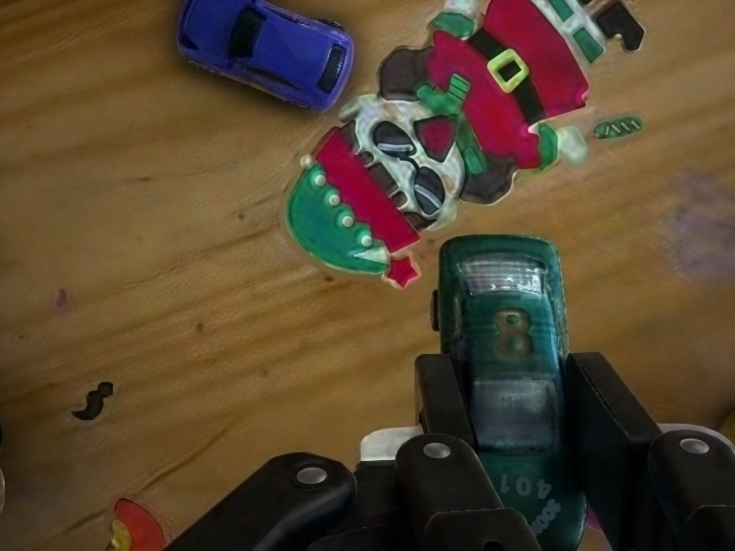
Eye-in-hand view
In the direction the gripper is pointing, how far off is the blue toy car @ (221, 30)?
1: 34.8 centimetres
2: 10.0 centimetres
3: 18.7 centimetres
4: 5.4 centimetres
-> 3
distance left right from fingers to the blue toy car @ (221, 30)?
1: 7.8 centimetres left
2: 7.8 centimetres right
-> 1
